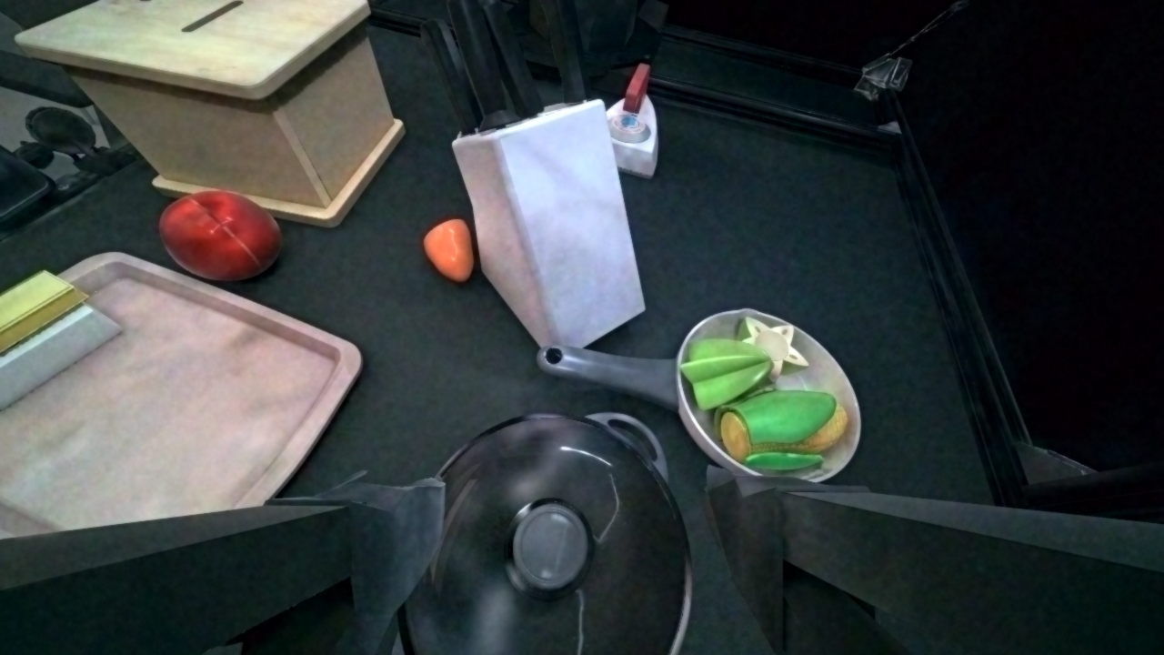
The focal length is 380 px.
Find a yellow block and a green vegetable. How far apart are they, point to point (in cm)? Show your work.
Yellow block: pixel (17, 319), depth: about 21.0 cm
Green vegetable: pixel (786, 422), depth: about 21.3 cm
Offset in the image plane: about 42.9 cm
Depth offset = 21.3 - 21.0 = 0.3 cm
Total distance = sqrt(offset in the image plane^2 + depth offset^2) = sqrt(42.9^2 + 0.3^2) = 42.9 cm
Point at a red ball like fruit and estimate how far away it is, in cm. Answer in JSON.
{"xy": [264, 243], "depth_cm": 26.0}
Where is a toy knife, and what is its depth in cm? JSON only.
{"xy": [434, 37], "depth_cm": 19.5}
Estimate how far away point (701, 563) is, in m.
0.213
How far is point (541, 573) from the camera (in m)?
0.130
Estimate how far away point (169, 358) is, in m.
0.242
